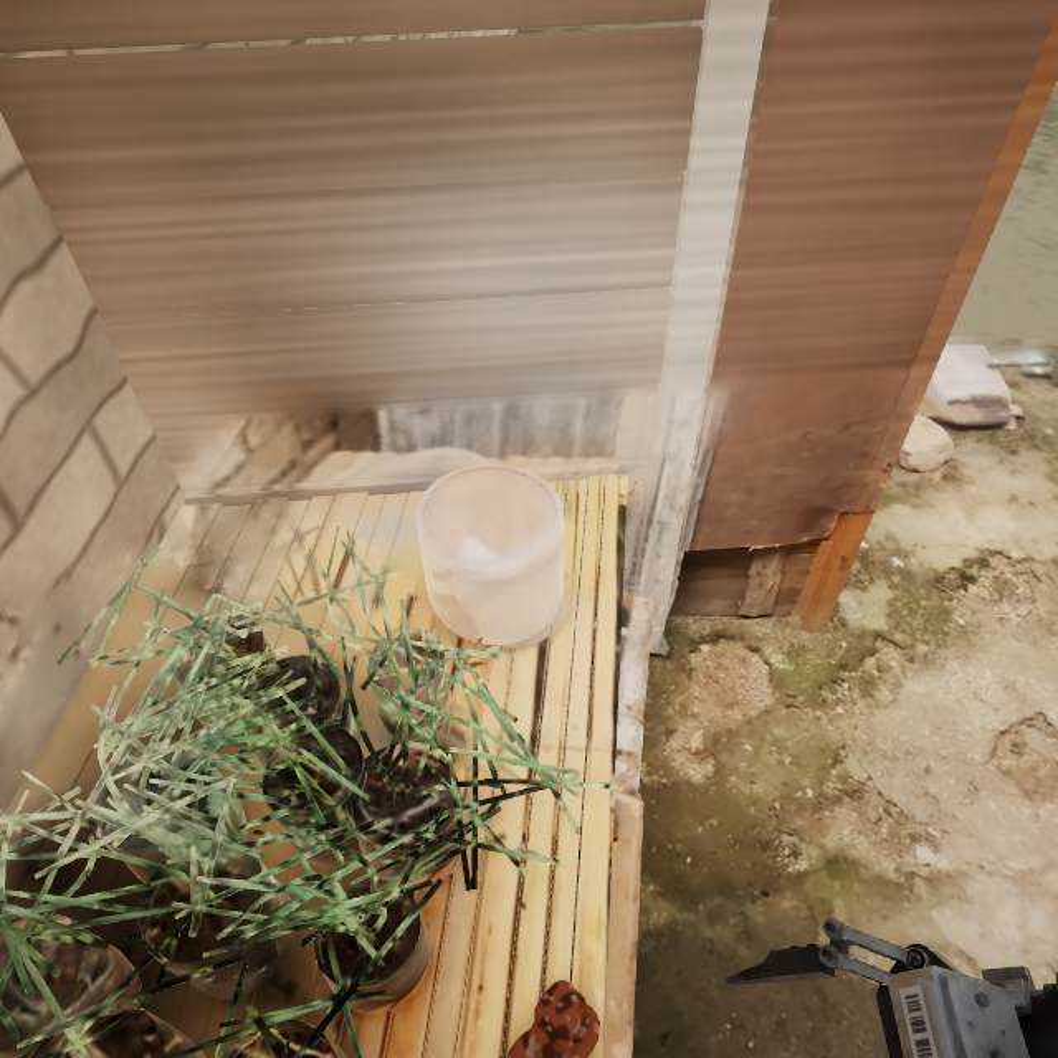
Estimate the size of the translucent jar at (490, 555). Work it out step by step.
Actual span ≈ 18.4 cm
Edges: (490, 462), (490, 644)
Span in pixels = 644 - 462 = 182 px
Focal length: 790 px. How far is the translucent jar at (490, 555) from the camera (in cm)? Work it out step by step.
Distance from the camera = focal length · actual span / span in pixels = 790 · 18.4 / 182 = 79.9 cm
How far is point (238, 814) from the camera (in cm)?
65.5
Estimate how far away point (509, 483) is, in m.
0.795
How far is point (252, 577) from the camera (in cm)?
87.2
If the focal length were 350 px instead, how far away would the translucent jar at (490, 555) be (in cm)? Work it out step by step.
Distance from the camera = focal length · actual span / span in pixels = 350 · 18.4 / 182 = 35.4 cm
